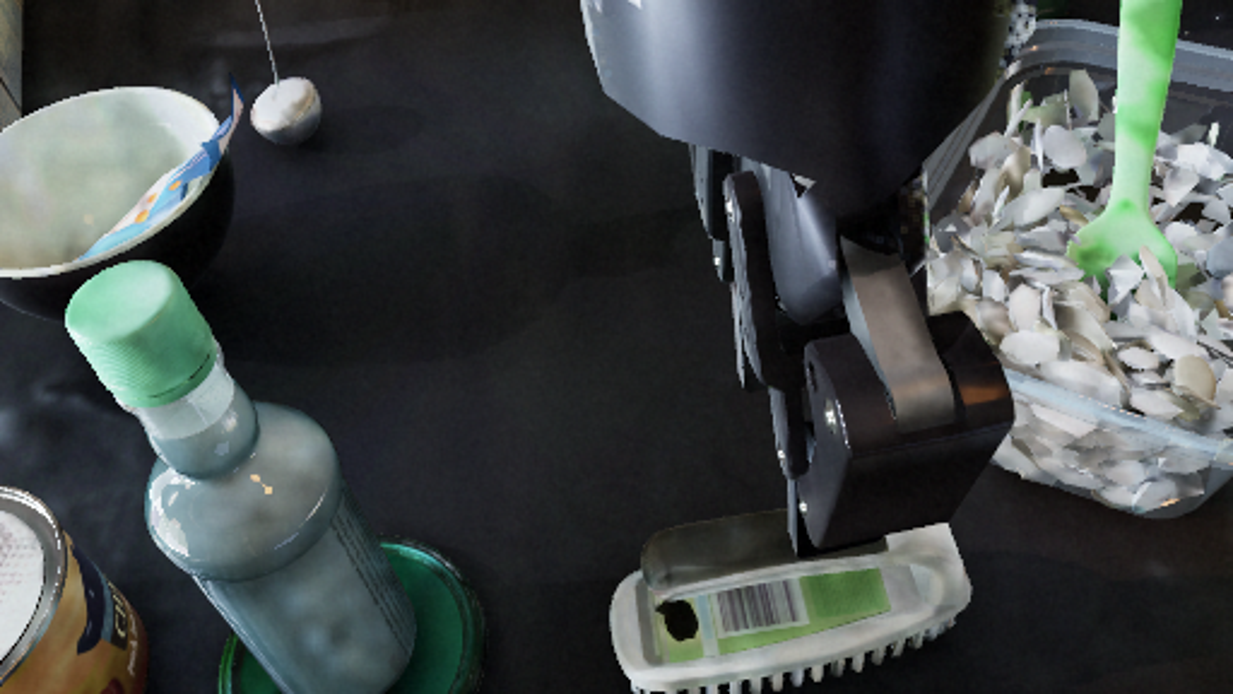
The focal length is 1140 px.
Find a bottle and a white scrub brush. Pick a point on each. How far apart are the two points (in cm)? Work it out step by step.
Bottle: at (210, 483), depth ≈ 27.8 cm
White scrub brush: at (897, 589), depth ≈ 33.3 cm
Difference across the image ≈ 18.5 cm
Depth difference = 33.3 - 27.8 = 5.5 cm
Total distance = sqrt(difference across the image^2 + depth difference^2) = sqrt(18.5^2 + 5.5^2) = 19.3 cm
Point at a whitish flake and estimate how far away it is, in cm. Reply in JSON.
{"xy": [1031, 201], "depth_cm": 41.6}
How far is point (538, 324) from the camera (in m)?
0.461
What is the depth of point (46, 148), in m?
0.496
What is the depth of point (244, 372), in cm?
46.4
